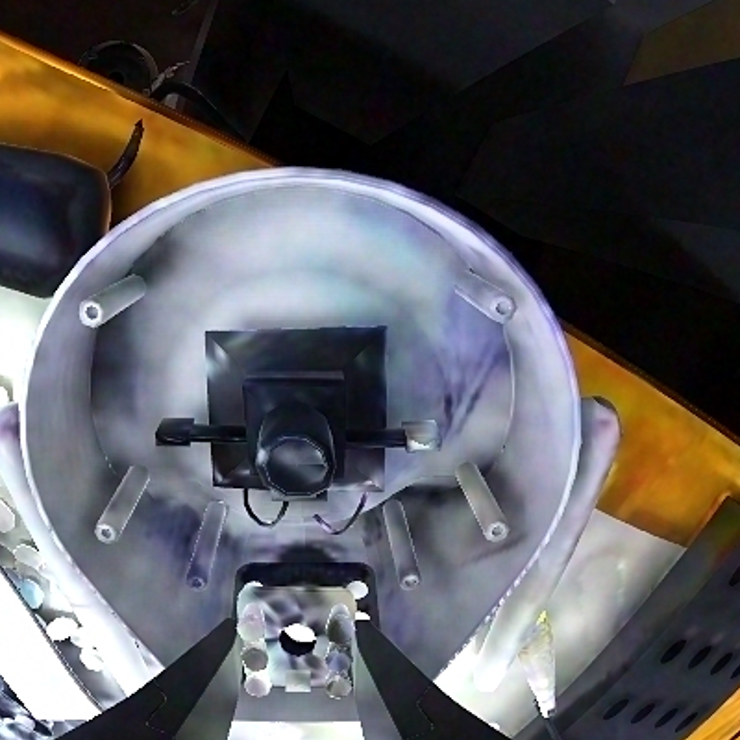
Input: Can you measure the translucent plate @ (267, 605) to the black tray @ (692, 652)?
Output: 8.0 in
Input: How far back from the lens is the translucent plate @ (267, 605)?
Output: 4.9 in
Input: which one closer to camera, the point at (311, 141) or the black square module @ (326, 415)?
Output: the black square module @ (326, 415)
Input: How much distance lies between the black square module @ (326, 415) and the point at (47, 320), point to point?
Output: 2.4 in
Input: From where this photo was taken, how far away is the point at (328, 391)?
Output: 4.6 in
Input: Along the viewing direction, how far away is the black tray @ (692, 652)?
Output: 8.2 in
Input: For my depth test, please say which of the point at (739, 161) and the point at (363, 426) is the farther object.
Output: the point at (739, 161)
